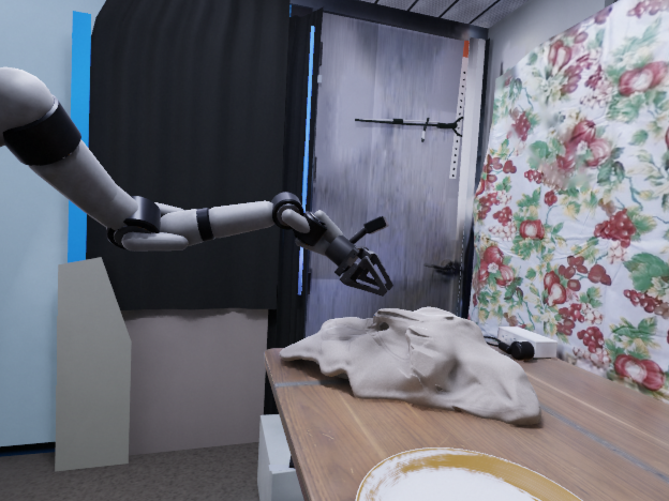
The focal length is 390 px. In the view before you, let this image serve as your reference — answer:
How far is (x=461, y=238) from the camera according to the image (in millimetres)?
2378

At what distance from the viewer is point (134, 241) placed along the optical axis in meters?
0.680

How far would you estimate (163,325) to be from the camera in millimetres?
1915

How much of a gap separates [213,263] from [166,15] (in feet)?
3.811

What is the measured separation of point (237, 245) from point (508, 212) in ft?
4.199

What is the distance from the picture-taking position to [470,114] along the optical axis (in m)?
2.328

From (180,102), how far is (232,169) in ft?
1.253

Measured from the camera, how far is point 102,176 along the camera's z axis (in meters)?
0.613

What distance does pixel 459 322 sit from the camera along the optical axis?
773 mm

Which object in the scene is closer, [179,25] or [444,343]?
[444,343]

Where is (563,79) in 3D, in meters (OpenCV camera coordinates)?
(0.593, -0.444, 1.010)

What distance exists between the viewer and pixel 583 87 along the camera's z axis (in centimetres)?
95.3

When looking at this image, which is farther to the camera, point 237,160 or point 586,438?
point 237,160

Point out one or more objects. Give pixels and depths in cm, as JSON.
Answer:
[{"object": "beige jacket", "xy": [454, 370], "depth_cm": 72.3}]

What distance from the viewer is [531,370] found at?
2.974 ft

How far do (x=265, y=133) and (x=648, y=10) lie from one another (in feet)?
4.937

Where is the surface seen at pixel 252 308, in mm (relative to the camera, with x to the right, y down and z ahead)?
(-418, 296, 1983)

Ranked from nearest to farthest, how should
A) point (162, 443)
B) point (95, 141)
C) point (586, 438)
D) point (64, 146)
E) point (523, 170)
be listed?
point (64, 146) < point (586, 438) < point (523, 170) < point (95, 141) < point (162, 443)
